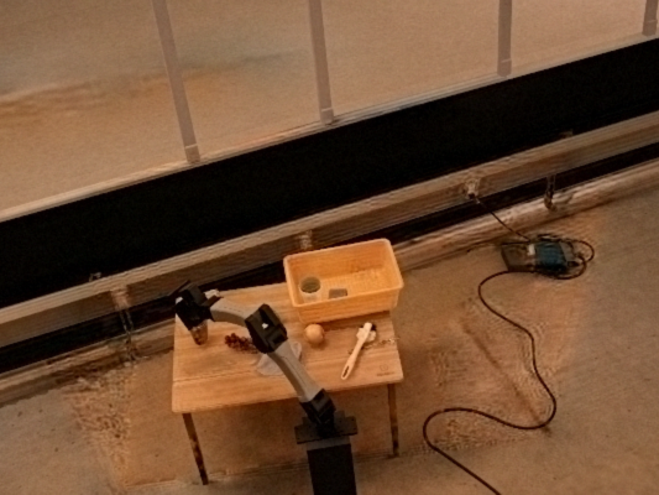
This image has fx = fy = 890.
[request] The orange yellow bin at (375, 293) — depth in feet? Leave out the unit.
[reply] 10.3
[request] More than 8 feet between the camera and pixel (286, 290)?
[reply] Yep
[request] camera to the battery charger at (523, 262) distance pls
I need it in feet. Leave out the unit.
[reply] 13.1
[request] Which is nearest the camera out of pixel (246, 322) and pixel (335, 329)?
[reply] pixel (246, 322)
[request] How far from pixel (288, 331) is the white dish brush at (369, 332) in feet? Leave out the unit.
[reply] 1.0
[request] distance camera the white dish brush at (369, 332)
I need it in feet. Leave out the unit.
[reply] 10.3
